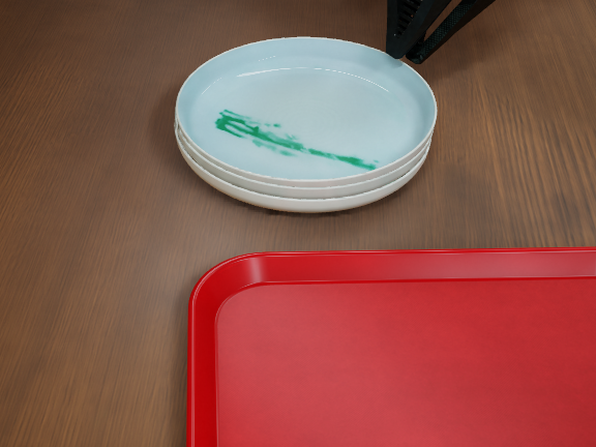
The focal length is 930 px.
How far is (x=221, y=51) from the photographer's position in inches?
31.44

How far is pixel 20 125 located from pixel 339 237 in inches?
10.42

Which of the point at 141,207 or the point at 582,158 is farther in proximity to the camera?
the point at 582,158

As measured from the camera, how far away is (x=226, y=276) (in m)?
0.561

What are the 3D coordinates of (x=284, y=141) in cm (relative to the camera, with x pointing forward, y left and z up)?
(65.9, 1.0, 5.8)

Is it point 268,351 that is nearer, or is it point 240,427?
point 240,427

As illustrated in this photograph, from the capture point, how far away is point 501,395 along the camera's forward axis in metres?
0.511

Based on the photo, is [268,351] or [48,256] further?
[48,256]

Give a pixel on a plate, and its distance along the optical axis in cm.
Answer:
(348,116), 68.3 cm

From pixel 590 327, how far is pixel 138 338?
0.868 feet

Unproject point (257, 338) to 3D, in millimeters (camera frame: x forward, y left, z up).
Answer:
(534, 23, -66)

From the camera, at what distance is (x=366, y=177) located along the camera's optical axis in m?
0.604

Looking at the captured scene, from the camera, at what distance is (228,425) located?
1.592ft

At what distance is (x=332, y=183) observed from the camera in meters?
0.598

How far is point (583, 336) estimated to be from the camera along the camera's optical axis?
54.9 centimetres

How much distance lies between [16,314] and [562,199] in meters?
0.375

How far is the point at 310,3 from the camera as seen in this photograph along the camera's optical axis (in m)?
0.876

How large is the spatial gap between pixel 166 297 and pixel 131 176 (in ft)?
0.415
